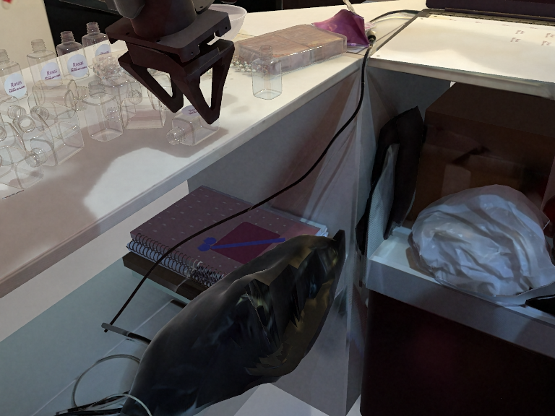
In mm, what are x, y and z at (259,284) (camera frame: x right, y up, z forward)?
(-21, -87, 634)

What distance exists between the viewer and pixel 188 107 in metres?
0.578

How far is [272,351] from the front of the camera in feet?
2.076

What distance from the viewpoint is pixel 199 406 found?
662 mm

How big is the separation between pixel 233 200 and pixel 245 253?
164 mm

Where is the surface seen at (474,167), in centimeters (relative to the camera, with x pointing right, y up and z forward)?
(33.3, 6.9, 94.7)

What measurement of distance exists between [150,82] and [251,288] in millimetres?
244

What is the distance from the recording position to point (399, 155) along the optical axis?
952 millimetres

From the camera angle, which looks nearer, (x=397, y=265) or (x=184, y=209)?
(x=397, y=265)

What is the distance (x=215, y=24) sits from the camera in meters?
0.480

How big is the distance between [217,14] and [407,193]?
61.8cm

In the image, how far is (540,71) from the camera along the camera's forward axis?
2.208ft

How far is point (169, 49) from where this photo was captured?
1.534 feet

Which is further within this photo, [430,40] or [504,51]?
[430,40]

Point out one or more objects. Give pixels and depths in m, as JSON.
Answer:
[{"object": "white plastic bag", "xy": [496, 224], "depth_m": 0.859}, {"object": "black plastic bag", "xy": [235, 327], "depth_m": 0.600}]

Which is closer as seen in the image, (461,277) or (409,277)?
(461,277)

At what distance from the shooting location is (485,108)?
94.7 cm

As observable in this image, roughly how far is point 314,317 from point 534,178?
0.462 meters
